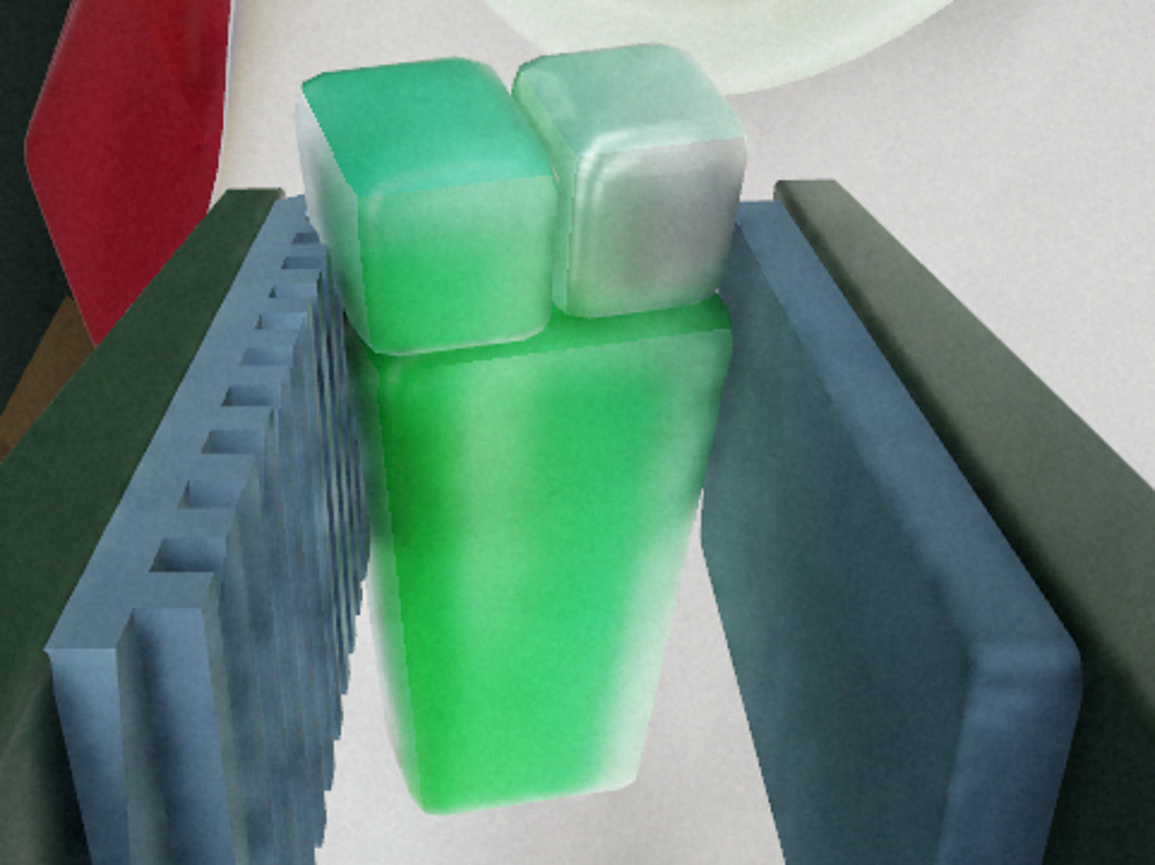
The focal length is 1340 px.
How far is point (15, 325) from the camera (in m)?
1.931
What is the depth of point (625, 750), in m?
0.116
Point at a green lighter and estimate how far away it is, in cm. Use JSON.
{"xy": [608, 222], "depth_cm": 6.5}
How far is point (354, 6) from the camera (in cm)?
28.6
